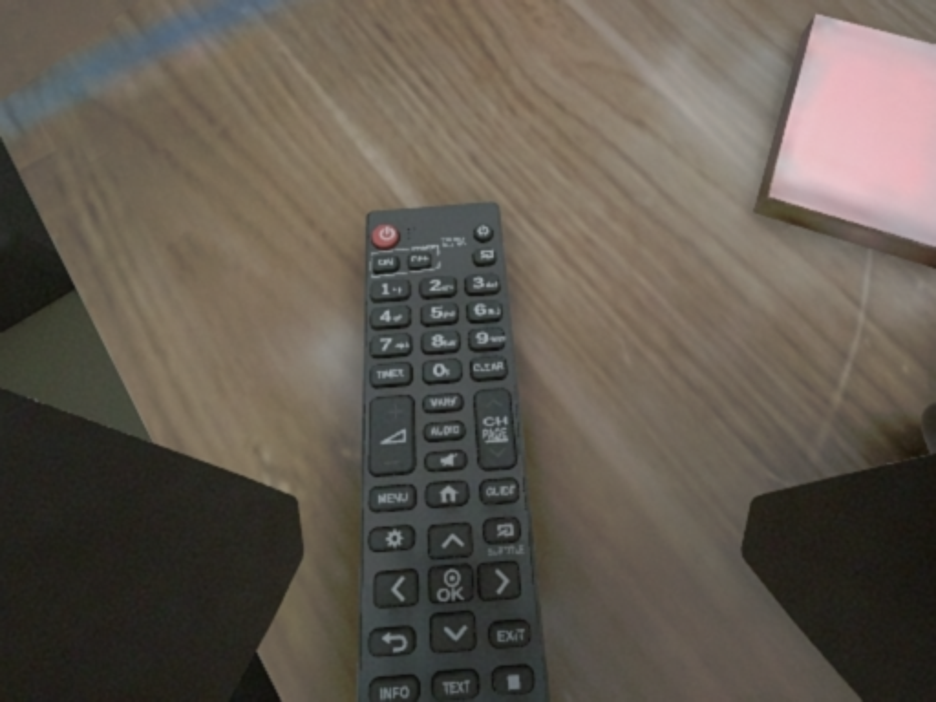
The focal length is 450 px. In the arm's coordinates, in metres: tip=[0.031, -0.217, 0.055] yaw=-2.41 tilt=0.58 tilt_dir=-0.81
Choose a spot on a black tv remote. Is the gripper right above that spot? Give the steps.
Black tv remote: at (476, 563)
Going straight down, the gripper lands at: (508, 510)
Error right in the picture ≈ -0.008 m
Error up in the picture ≈ -0.012 m
Picture right, in the arm's axes = (cos(yaw), sin(yaw)) = (cos(-2.41), sin(-2.41)) = (-0.744, -0.668)
Picture up, in the arm's axes = (-sin(yaw), cos(yaw)) = (0.668, -0.744)
Move = error right × picture right + error up × picture up = -0.008 × (-0.744, -0.668) + (-0.012) × (0.668, -0.744) = (-0.002, 0.014) m
New position = tip + move = (0.031, -0.217) + (-0.002, 0.014) = (0.029, -0.203) m
Distance to move = √((-0.002)² + 0.014²) = 0.014 m
Lined up (within 0.02 m)? 0.014 < 0.02, so yes
